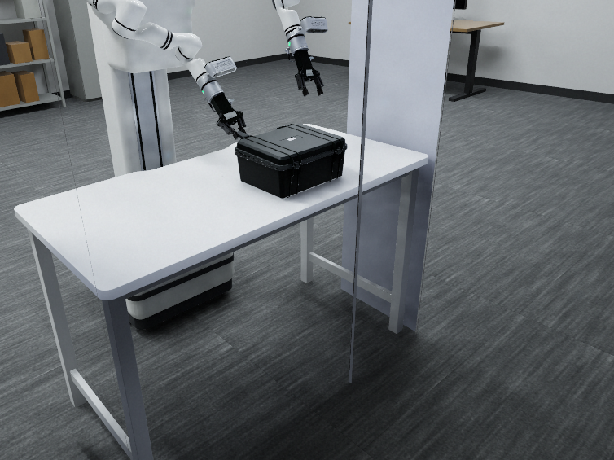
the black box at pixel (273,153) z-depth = 1.4 m.
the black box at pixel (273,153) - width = 0.3 m.
